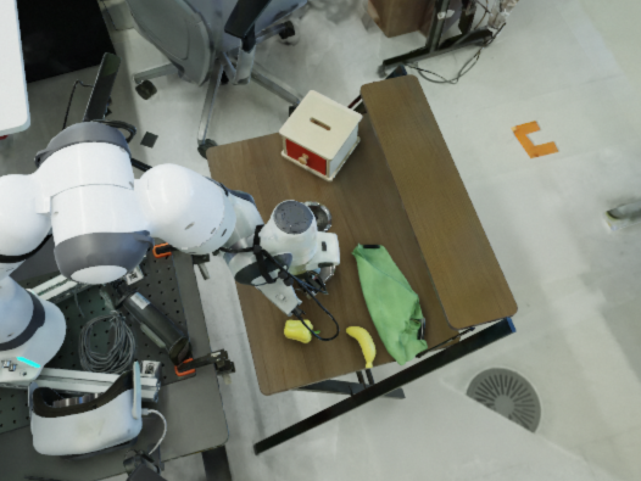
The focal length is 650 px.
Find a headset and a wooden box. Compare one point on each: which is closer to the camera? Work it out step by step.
Headset: pixel (60, 431), depth ≈ 115.9 cm
Wooden box: pixel (327, 119), depth ≈ 156.2 cm
Compare the depths: 115.9 < 156.2
Closer: headset
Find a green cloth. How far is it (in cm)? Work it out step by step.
Pixel: (399, 337)
Edge pixels: (369, 245), (414, 356)
Span in the image = √((414 − 369)² + (356 − 245)²) = 120 px
True span ≈ 26.6 cm
Depth = focal length × true span ÷ span in the image = 650 × 26.6 ÷ 120 = 144.1 cm
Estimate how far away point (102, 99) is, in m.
1.303
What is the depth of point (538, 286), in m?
2.210
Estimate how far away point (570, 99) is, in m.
2.578
